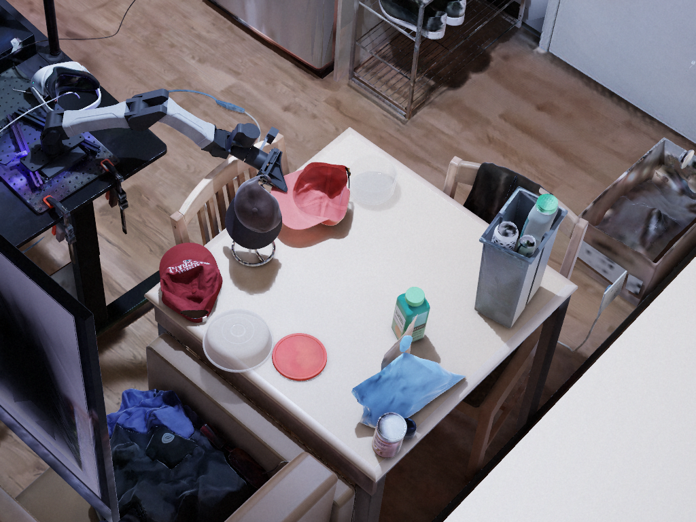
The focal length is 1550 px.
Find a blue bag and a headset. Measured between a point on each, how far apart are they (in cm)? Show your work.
Blue bag: at (403, 380), depth ≈ 425.3 cm
Headset: at (44, 77), depth ≈ 474.4 cm
Difference across the image ≈ 140.3 cm
Depth difference = 474.4 − 425.3 = 49.1 cm
Total distance = √(difference across the image² + depth difference²) = √(140.3² + 49.1²) = 148.6 cm
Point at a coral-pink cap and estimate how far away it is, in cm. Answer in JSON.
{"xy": [325, 192], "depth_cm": 476.4}
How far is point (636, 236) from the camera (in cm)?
549.9
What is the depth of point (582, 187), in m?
5.866
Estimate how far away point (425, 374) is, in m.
4.261
